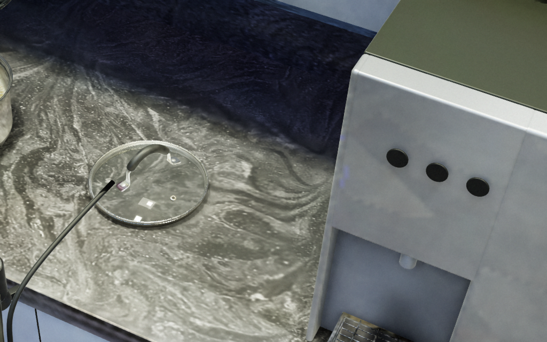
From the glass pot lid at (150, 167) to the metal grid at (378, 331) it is 0.40m.
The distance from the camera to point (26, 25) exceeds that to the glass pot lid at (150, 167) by 0.27m.
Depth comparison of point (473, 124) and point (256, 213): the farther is point (256, 213).
